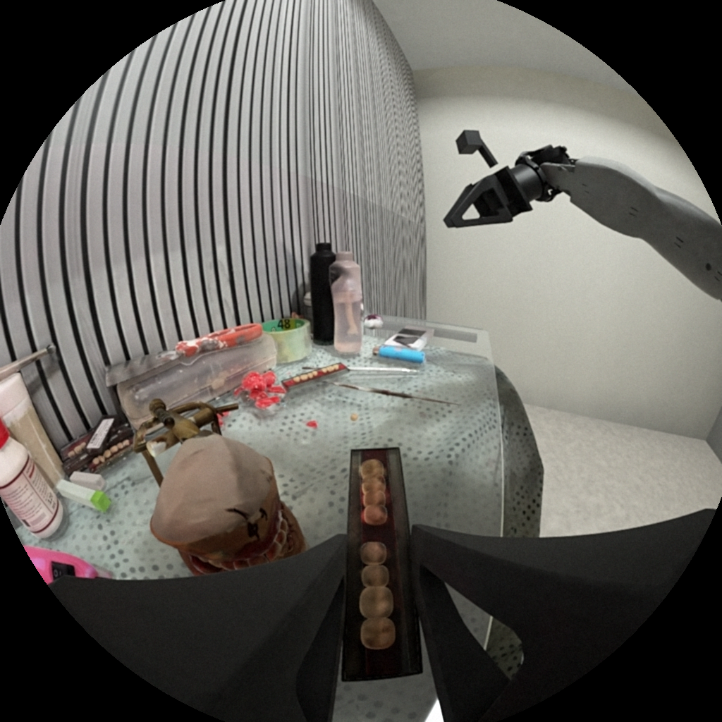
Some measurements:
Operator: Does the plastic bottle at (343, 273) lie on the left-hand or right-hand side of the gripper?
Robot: left
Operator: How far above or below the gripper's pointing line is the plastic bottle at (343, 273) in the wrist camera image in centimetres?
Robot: 21.5 up
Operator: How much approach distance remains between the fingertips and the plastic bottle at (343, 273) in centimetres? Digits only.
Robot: 26.8
